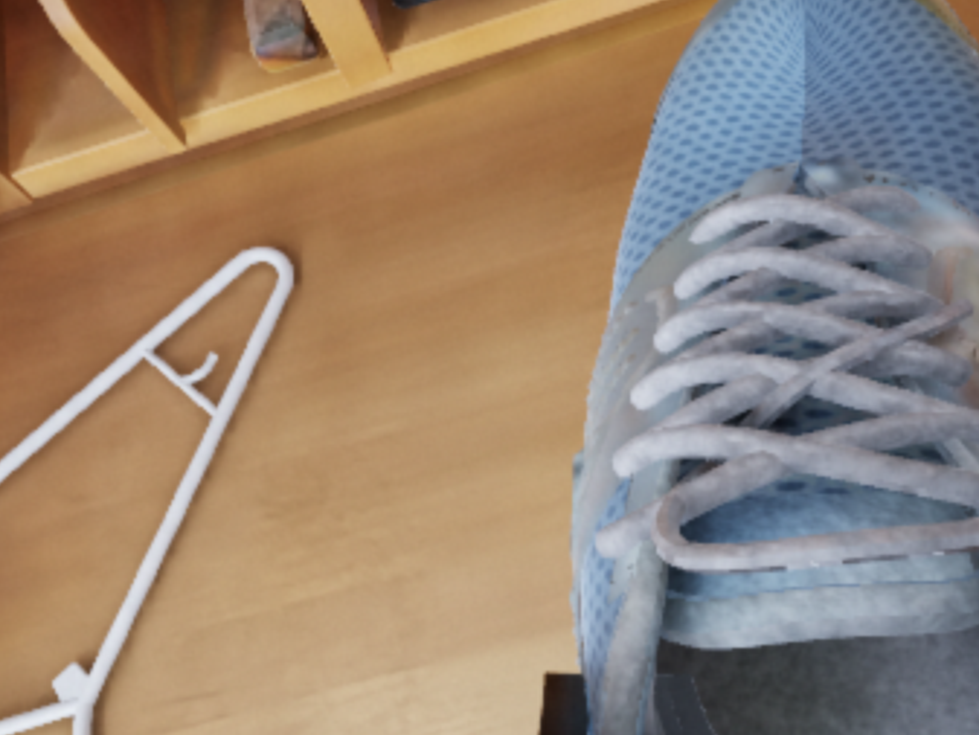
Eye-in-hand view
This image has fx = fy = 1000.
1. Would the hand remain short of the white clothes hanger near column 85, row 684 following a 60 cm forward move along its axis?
no
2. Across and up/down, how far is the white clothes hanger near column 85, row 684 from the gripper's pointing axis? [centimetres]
left: 22.8 cm / down: 9.7 cm
